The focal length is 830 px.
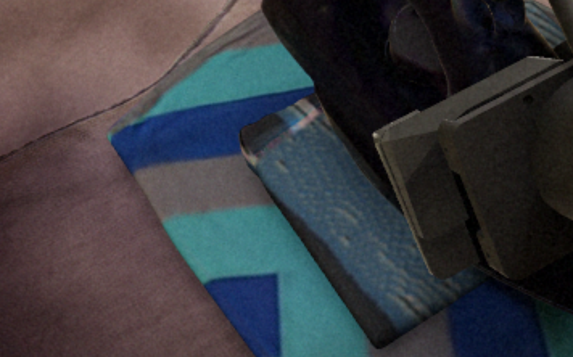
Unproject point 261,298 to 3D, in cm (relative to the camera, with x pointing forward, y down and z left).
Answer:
(45.1, 6.5, 1.4)

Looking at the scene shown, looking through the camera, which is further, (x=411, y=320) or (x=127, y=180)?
(x=127, y=180)

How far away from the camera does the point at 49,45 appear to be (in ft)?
2.021

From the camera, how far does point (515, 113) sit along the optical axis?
292 millimetres

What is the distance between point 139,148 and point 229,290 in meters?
0.122

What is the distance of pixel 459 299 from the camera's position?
1.405ft

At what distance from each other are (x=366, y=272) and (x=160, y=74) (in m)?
0.230

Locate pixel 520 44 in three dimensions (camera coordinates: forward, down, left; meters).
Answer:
(0.331, -0.053, -0.093)

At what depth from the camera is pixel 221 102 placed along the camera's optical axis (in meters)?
0.534

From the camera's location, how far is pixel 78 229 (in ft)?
1.692

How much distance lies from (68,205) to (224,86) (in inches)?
5.02

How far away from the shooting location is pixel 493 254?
0.307 meters

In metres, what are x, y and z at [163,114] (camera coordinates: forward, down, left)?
(0.537, -0.041, 0.081)

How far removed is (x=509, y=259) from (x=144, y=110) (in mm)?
304

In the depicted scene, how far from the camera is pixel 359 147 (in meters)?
0.423

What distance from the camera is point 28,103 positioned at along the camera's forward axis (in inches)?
23.08

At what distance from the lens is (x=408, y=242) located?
44.2 cm

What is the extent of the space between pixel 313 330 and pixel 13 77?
31.5cm
